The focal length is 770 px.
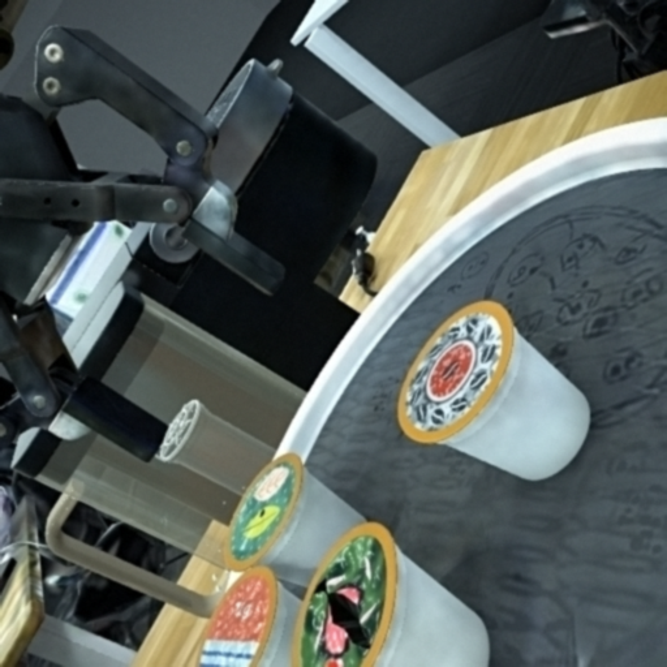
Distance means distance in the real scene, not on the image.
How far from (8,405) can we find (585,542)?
204 millimetres

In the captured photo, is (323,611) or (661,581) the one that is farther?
(323,611)

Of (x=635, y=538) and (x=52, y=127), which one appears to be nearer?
(x=635, y=538)

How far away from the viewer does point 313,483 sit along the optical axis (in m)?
0.30

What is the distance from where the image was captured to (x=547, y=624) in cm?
21.5

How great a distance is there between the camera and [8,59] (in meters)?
0.33

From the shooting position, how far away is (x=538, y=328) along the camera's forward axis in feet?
0.96

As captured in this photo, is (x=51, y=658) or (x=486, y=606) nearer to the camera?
(x=486, y=606)

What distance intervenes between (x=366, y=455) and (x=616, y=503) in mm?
150

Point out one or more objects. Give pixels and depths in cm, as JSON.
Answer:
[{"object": "cup", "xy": [512, 390], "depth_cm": 22.5}]

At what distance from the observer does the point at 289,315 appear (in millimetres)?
534

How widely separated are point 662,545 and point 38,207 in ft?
0.69

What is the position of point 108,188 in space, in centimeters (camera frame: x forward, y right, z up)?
(24.9, -7.3, 4.7)

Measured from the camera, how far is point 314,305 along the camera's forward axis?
53.8cm

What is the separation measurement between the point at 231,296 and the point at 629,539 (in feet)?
1.16

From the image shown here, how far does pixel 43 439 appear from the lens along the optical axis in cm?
42.3

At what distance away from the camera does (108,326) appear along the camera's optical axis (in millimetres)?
421

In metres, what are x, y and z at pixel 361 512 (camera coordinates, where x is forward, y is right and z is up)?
(0.329, 0.012, -0.077)
